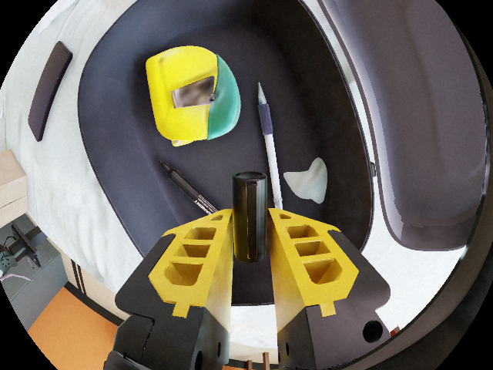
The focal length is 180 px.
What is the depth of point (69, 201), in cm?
20.5
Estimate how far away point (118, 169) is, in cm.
13.8
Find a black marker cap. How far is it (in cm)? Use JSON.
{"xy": [249, 223], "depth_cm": 7.7}
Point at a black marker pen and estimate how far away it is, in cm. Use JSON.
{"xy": [193, 194], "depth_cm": 17.7}
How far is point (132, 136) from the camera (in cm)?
16.4
